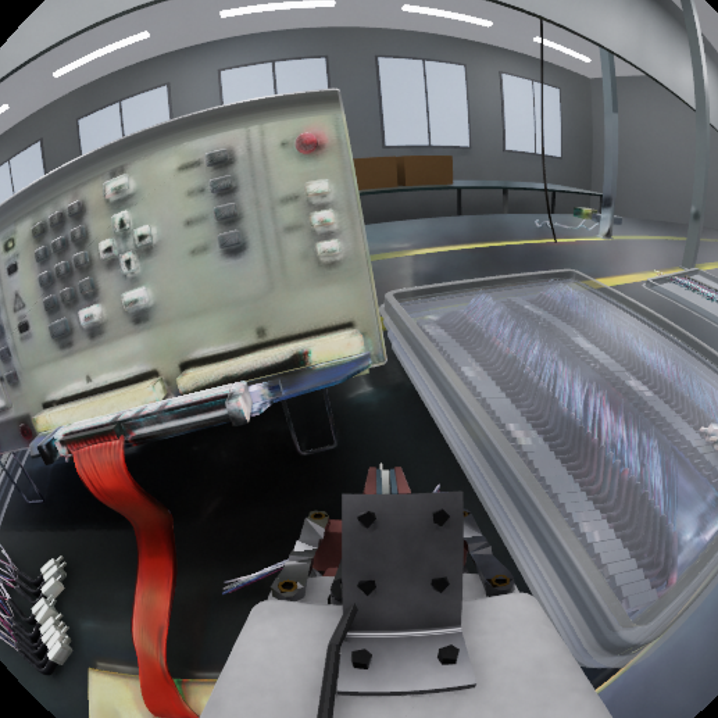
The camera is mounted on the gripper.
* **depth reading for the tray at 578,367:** 9.1 in
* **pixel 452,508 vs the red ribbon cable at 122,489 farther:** the red ribbon cable at 122,489
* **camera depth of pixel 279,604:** 2.8 in
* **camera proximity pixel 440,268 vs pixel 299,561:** pixel 299,561
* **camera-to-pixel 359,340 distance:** 6.2 in
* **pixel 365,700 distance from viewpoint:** 1.6 in
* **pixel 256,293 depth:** 6.0 in
